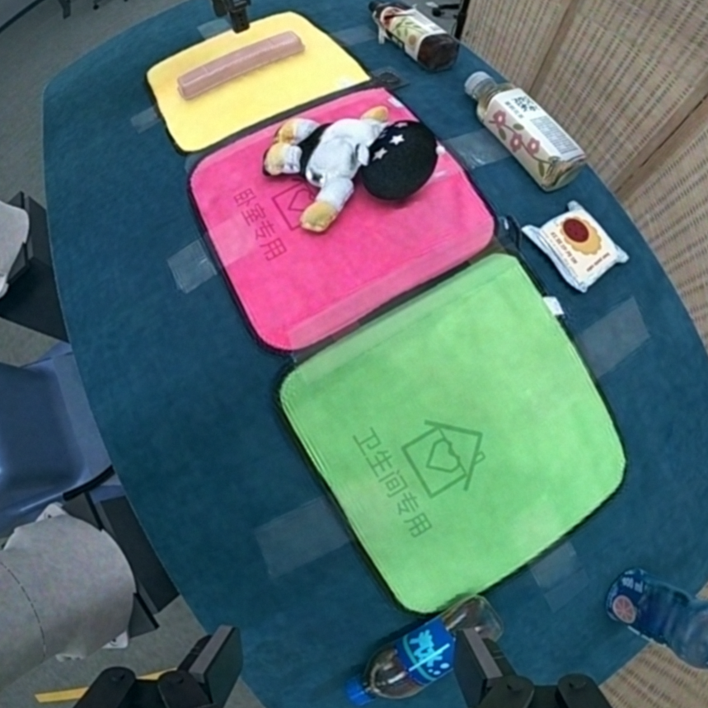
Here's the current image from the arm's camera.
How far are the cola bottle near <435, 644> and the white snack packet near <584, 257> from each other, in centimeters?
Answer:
About 42.2 cm apart.
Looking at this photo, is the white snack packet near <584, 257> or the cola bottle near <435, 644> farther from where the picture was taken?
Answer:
The white snack packet is further.
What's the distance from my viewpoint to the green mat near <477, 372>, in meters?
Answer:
Its depth is about 0.360 m.
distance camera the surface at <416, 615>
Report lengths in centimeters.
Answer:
The depth is 31.0 cm.
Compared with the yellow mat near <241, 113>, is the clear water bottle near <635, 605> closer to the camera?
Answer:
Yes.
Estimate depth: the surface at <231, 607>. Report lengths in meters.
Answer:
Depth: 0.315 m.
